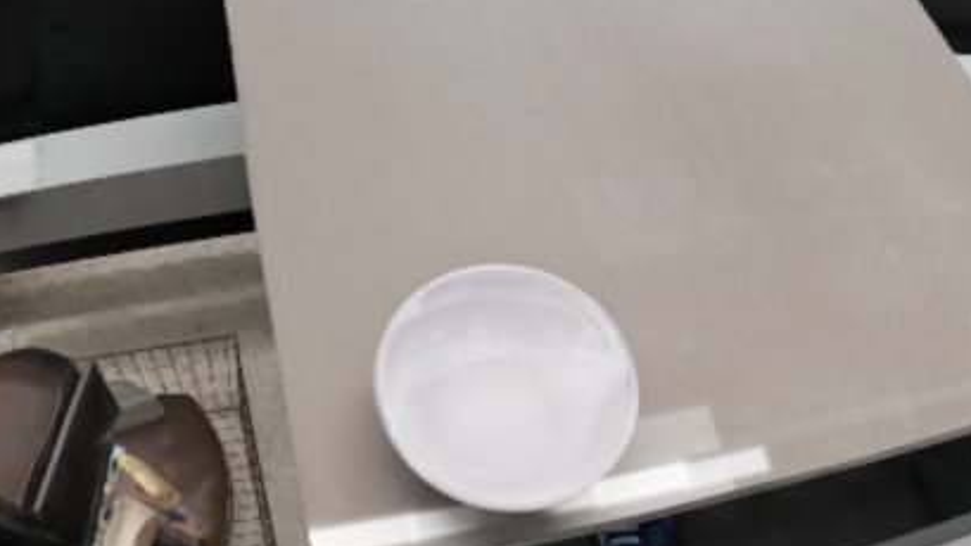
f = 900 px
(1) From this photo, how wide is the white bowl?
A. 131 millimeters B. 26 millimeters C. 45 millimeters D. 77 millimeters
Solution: A
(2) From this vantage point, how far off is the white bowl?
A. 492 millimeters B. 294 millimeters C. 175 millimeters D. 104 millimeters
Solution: A
